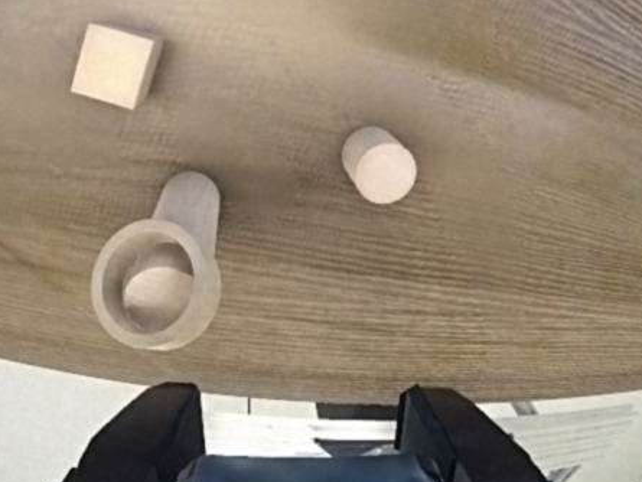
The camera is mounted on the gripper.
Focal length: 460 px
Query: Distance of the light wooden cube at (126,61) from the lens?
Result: 16.5cm
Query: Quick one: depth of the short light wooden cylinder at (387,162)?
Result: 20.2cm
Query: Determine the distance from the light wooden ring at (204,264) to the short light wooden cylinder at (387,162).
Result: 10.1cm
